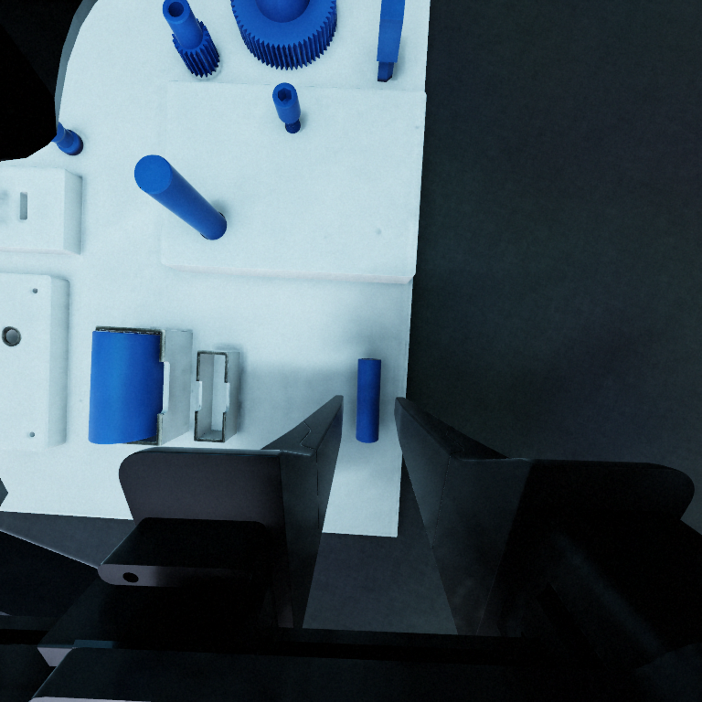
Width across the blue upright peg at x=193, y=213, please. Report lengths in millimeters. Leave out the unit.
16

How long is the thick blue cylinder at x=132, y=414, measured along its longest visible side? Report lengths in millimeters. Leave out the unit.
58

